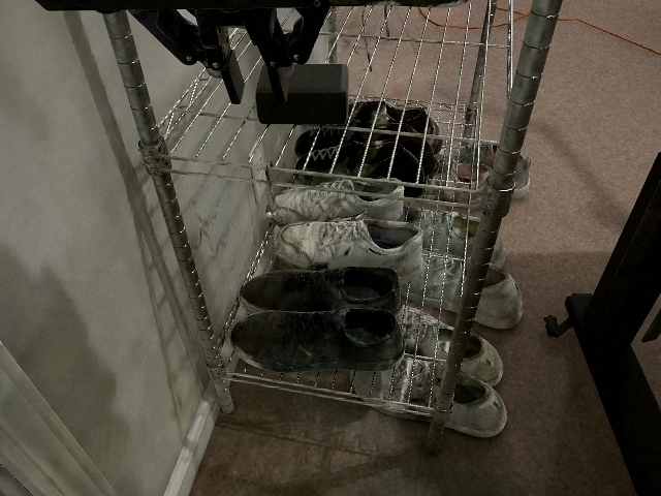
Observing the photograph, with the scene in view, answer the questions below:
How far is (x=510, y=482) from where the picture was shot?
36.29 inches

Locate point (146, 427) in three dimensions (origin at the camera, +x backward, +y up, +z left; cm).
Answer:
(-76.6, -24.7, 25.4)

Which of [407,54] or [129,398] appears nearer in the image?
[129,398]

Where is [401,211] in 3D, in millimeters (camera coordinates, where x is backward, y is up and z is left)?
(-1116, 74, -142)

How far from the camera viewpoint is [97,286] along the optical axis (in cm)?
60.7

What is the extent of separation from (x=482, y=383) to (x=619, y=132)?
1.055 meters

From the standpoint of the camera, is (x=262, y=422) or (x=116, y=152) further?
(x=262, y=422)

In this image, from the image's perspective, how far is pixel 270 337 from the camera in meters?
0.888

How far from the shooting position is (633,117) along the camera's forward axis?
1689mm

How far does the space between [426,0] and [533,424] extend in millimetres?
741

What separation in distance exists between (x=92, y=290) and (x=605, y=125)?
1.570 m

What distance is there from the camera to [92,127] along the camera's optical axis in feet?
1.853

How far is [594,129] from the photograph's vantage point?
5.404ft

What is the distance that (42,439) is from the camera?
51.4 centimetres

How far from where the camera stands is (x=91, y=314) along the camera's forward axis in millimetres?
602

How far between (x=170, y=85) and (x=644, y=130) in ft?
4.799

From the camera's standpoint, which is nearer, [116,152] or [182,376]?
[116,152]
